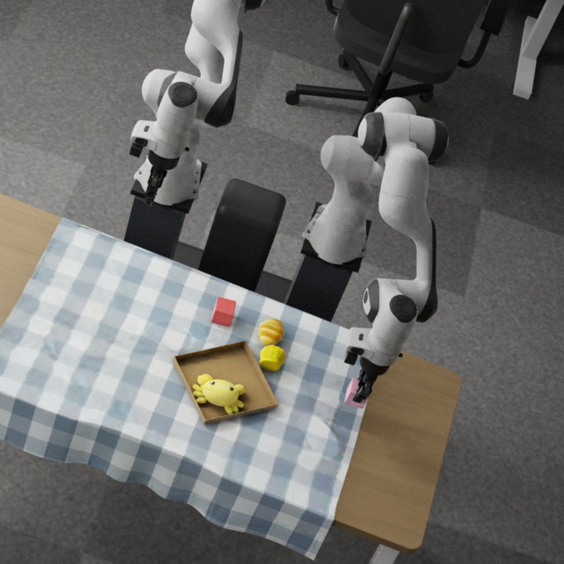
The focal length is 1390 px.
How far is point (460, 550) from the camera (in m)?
4.251
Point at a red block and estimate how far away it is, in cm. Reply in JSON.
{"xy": [222, 305], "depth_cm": 360.8}
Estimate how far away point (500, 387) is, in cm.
473.5
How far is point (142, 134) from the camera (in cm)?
330.5
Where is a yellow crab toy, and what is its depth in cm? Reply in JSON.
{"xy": [215, 396], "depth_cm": 341.0}
